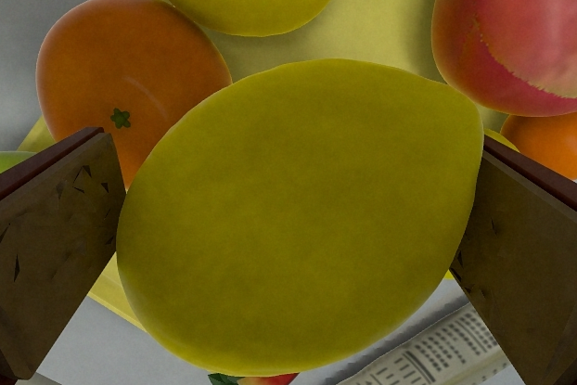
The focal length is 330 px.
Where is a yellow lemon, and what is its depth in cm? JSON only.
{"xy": [339, 178], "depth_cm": 4.2}
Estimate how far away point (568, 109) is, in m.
0.124
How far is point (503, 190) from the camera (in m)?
0.049
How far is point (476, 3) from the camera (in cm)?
11.4
